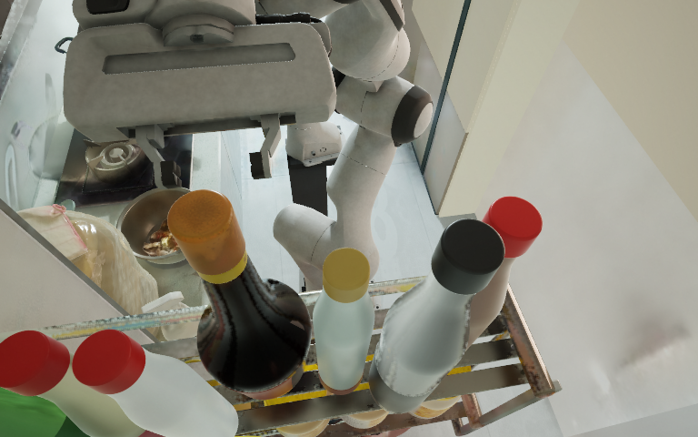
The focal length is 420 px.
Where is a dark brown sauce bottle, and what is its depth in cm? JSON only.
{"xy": [252, 350], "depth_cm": 31.0}
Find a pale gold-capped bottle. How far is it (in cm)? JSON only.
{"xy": [341, 321], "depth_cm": 26.5}
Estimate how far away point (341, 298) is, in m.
0.239
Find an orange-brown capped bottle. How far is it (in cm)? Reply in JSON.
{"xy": [195, 222], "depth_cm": 20.5}
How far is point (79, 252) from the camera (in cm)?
84.6
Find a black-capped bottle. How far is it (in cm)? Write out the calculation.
Position in the image: (424, 336)
Edges: (382, 325), (455, 365)
Apparent size = sqrt((455 - 382)^2 + (365 - 325)^2) = 83 px
True size ≈ 5.3 cm
Depth = focal length * true size / apparent size = 420 * 5.3 / 83 = 26.8 cm
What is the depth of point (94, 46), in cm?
31.0
